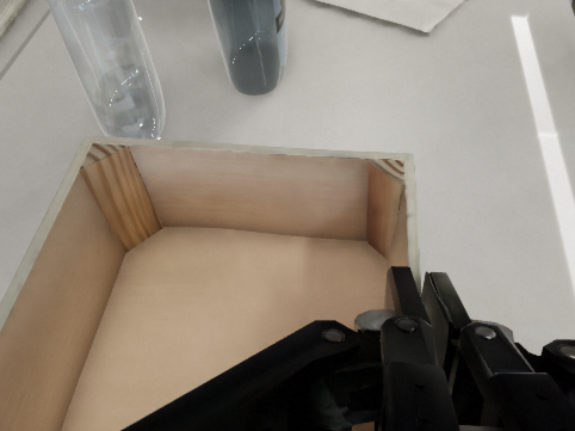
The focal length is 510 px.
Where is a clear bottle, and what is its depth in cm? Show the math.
Pixel: (111, 25)
Endpoints: (74, 68), (146, 44)
Size in the image = √((146 − 74)² + (68 − 44)²) = 76 px
Physical size ≈ 4.3 cm
Distance from the camera = focal length × physical size / size in the image = 510 × 4.3 / 76 = 28.9 cm
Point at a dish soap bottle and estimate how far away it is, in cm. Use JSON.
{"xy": [241, 0], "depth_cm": 30.0}
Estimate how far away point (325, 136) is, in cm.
35.4
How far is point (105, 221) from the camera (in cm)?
21.3
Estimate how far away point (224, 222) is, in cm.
24.2
